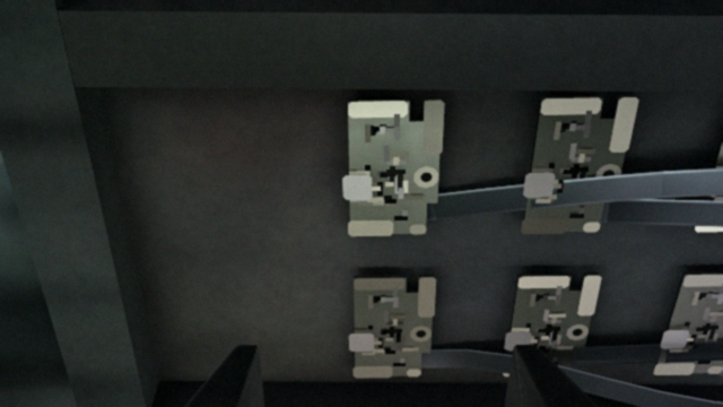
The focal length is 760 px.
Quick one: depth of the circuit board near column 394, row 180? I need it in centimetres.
It's roughly 17.6 centimetres from the lens.
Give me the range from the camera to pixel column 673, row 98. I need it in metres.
Maybe 0.169 metres.
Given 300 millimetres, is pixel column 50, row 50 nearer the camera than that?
yes
